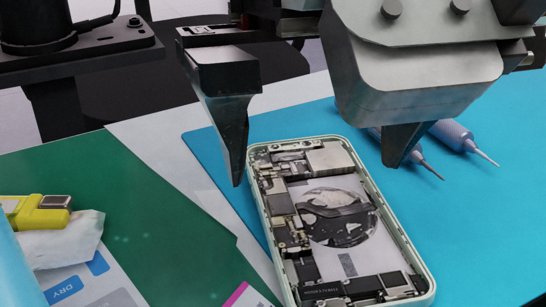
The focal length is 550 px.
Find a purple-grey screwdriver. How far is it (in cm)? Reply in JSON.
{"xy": [458, 140], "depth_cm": 35.6}
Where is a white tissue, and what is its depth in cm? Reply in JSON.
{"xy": [74, 247], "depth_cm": 28.6}
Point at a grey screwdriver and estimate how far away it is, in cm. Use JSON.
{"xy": [415, 152], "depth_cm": 34.4}
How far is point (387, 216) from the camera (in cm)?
30.3
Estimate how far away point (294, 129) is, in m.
0.39
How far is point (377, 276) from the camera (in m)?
0.27
